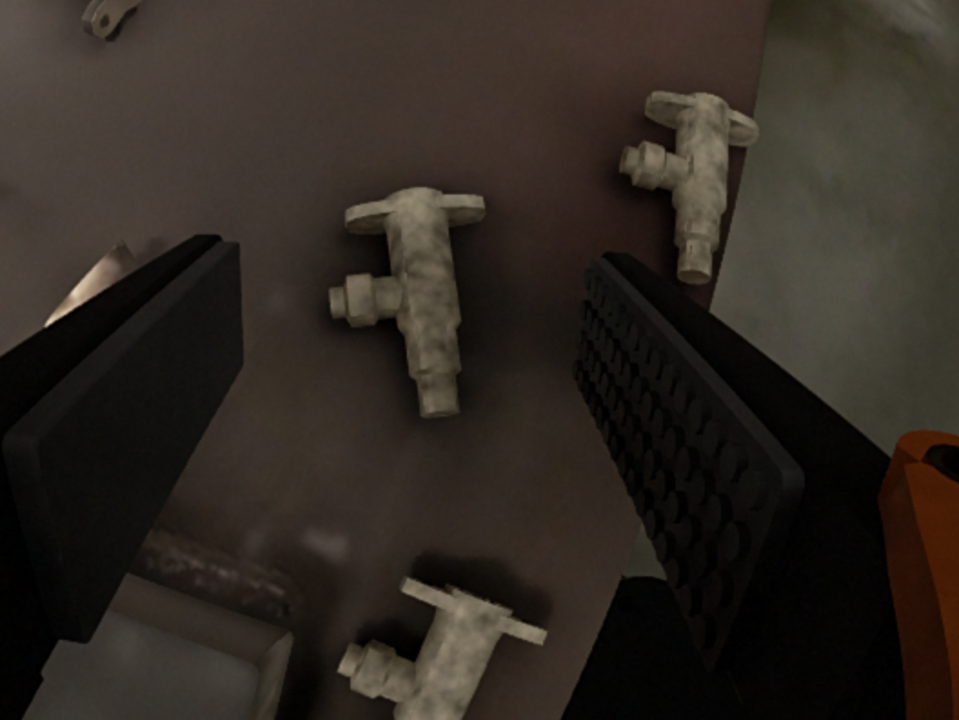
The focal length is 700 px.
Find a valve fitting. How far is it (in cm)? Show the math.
Position in the image: (411, 224)
Endpoints: (329, 290), (459, 307)
Size in pixels = sqrt((459 - 329)**2 + (307 - 290)**2) = 131 px
True size ~ 2.9 cm
Distance from the camera = focal length * true size / size in pixels = 700 * 2.9 / 131 = 15.5 cm
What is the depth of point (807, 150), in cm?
106.7
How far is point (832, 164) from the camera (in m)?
1.06
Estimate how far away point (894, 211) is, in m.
1.04
